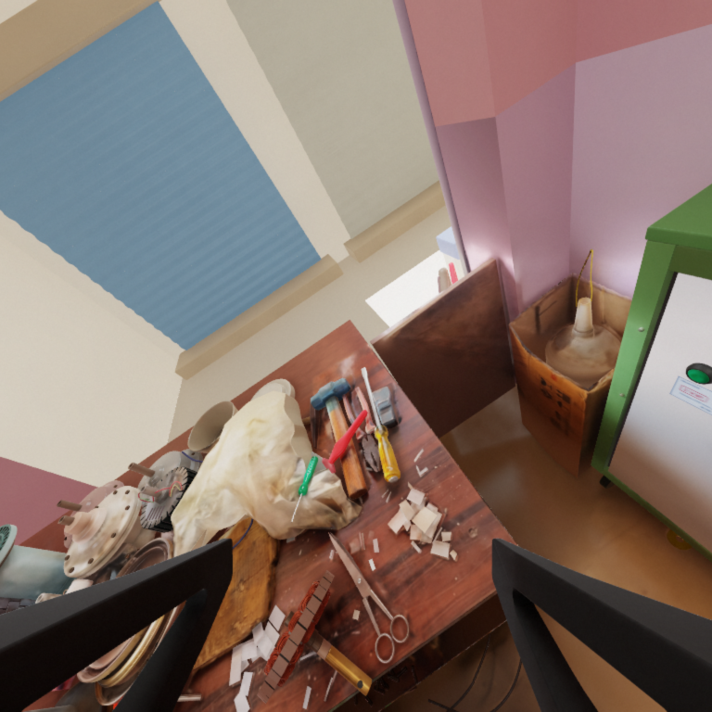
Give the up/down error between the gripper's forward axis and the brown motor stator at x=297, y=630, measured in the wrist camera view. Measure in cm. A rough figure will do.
Down by 24 centimetres

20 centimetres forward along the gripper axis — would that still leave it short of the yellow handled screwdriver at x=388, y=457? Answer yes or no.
Yes

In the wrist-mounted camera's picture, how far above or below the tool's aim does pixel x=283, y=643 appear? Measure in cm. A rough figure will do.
Down by 26 centimetres

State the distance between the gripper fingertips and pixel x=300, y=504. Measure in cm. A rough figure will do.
Roughly 44 centimetres

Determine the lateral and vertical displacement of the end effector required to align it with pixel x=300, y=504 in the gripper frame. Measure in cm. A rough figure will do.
Left by 12 centimetres, then down by 19 centimetres

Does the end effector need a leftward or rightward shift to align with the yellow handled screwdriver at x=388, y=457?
Right

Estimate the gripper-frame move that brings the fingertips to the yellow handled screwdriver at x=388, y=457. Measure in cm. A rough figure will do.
Right by 3 centimetres, then down by 12 centimetres, then forward by 40 centimetres

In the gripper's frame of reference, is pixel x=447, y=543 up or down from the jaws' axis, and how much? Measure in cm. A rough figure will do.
Down by 20 centimetres

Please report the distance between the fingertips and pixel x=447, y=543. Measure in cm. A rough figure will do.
Roughly 38 centimetres

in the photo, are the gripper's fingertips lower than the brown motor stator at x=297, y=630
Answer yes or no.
No

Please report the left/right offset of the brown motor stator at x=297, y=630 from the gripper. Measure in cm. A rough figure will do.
Left by 8 centimetres

